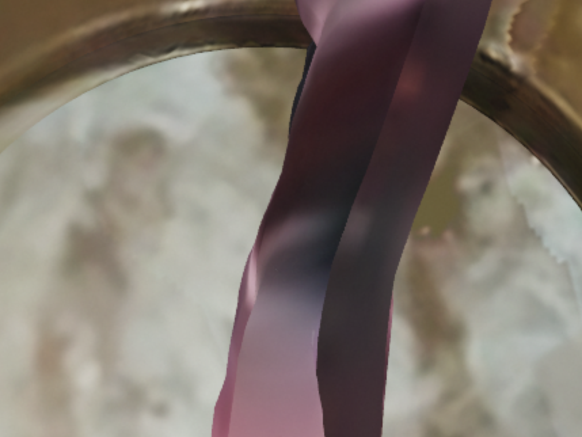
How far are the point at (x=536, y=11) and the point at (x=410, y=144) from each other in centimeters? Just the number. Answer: 13.2
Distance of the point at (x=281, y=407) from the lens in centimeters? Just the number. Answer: 9.1
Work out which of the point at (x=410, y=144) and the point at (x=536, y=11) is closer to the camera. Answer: point at (x=410, y=144)
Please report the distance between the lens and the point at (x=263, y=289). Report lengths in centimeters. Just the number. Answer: 10.2
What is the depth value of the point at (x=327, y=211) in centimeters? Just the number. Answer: 10.5
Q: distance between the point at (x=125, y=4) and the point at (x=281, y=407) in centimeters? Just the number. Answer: 14.9
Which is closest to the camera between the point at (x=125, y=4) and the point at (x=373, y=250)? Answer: point at (x=373, y=250)
